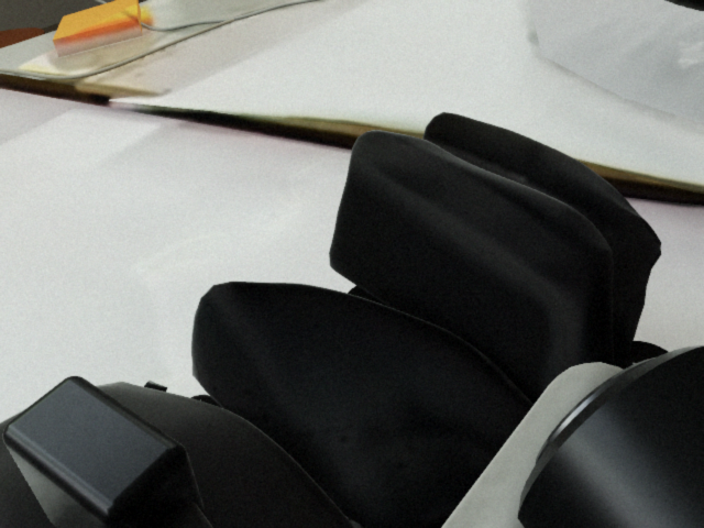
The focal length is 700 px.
[INFO] depth to the orange box at pixel (116, 21): 136.0 centimetres
[INFO] camera depth of pixel (354, 267): 38.0 centimetres
[INFO] more distant: pixel (507, 524) or pixel (483, 223): pixel (483, 223)
